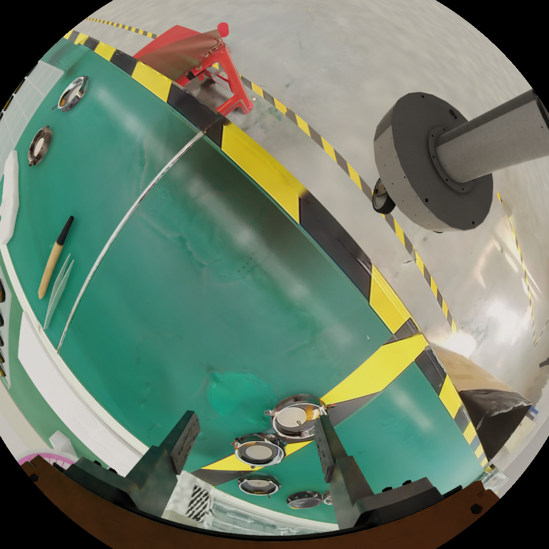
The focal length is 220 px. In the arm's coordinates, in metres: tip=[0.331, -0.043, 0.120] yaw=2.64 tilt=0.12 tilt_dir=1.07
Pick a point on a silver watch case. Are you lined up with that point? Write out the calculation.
Silver watch case: pixel (296, 423)
Spot straight below the gripper: (260, 380)
Error right in the image ≈ 0.029 m
Error up in the image ≈ -0.045 m
Image right, in the arm's axes = (cos(yaw), sin(yaw)) = (cos(2.64), sin(2.64)) = (-0.877, 0.481)
Image up, in the arm's axes = (-sin(yaw), cos(yaw)) = (-0.481, -0.877)
Move = error right × image right + error up × image up = 0.029 × (-0.877, 0.481) + (-0.045) × (-0.481, -0.877) = (-0.004, 0.053) m
New position = tip + move = (0.331, -0.043) + (-0.004, 0.053) = (0.327, 0.010) m
Distance to move = √((-0.004)² + 0.053²) = 0.053 m
Lined up (within 0.02 m)? 0.053 ≥ 0.02, so no
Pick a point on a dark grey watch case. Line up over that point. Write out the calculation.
Dark grey watch case: pixel (310, 501)
Spot straight below the gripper: (260, 380)
Error right in the image ≈ 0.055 m
Error up in the image ≈ -0.209 m
Image right, in the arm's axes = (cos(yaw), sin(yaw)) = (cos(2.64), sin(2.64)) = (-0.877, 0.481)
Image up, in the arm's axes = (-sin(yaw), cos(yaw)) = (-0.481, -0.877)
Move = error right × image right + error up × image up = 0.055 × (-0.877, 0.481) + (-0.209) × (-0.481, -0.877) = (0.052, 0.210) m
New position = tip + move = (0.331, -0.043) + (0.052, 0.210) = (0.383, 0.167) m
Distance to move = √(0.052² + 0.210²) = 0.216 m
Lined up to begin with (within 0.02 m)? 0.216 ≥ 0.02, so no
